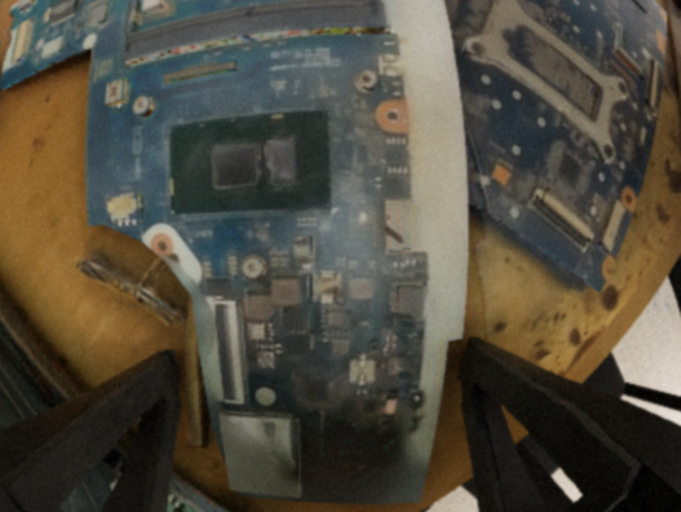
Report the distance the dark blue motherboard at column 570, row 131 lies ahead of the fingertips along the gripper's heading. -> The dark blue motherboard at column 570, row 131: 18 mm.
The point at column 442, row 11: nearer than 70 mm to the end effector's fingertips? Answer yes or no. -> No
how far the blue laptop motherboard at column 261, row 33 from gripper fingers -> About 91 mm straight-line.
